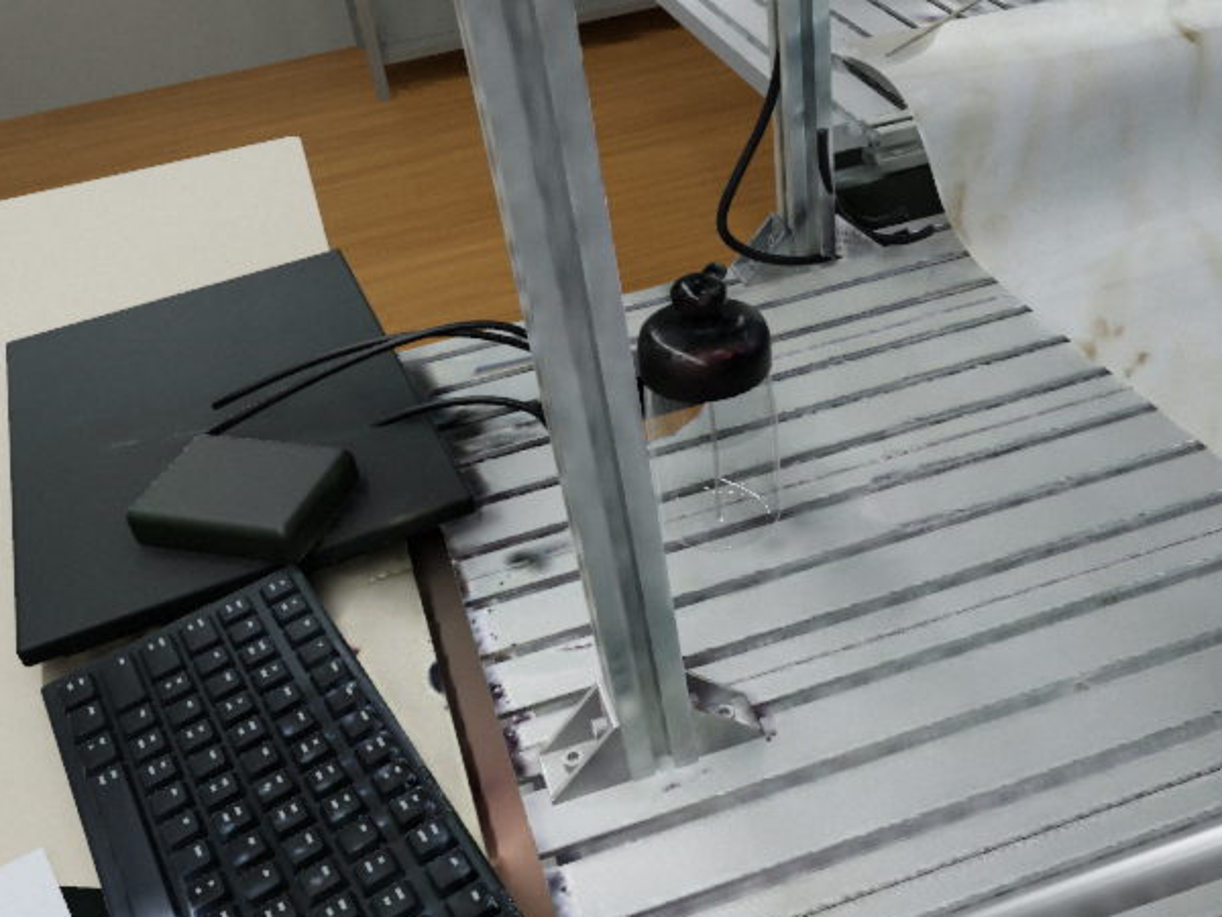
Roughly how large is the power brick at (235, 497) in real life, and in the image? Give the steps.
Physical size ≈ 10.3 cm
Opposite edges: (146, 489), (340, 508)
Apparent size = √((340 - 146)² + (508 - 489)²) = 195 px
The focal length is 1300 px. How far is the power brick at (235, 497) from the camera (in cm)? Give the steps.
Depth = focal length · physical size / apparent size = 1300 · 10.3 / 195 = 68.7 cm
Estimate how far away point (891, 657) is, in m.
0.584
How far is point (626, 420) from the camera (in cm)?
44.1
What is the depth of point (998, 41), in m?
0.939
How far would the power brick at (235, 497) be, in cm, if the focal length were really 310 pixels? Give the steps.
Depth = focal length · physical size / apparent size = 310 · 10.3 / 195 = 16.4 cm
